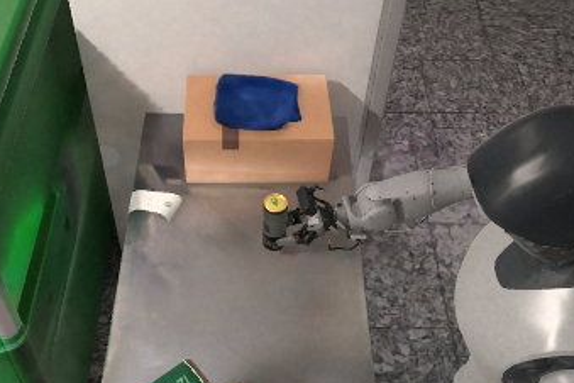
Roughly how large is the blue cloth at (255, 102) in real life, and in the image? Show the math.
Real size ~ 22.0 cm
Edge pixels: (213, 99), (297, 106)
Size in the image = sqrt((297 - 213)**2 + (106 - 99)**2) = 84 px
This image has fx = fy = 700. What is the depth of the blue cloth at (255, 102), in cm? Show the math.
Distance from the camera = focal length * real size / size in the image = 700 * 22.0 / 84 = 183.3 cm
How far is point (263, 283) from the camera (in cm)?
169.6
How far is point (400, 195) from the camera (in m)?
1.605
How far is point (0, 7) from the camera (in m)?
1.700
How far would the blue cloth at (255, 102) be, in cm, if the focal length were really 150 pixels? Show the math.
Distance from the camera = focal length * real size / size in the image = 150 * 22.0 / 84 = 39.3 cm
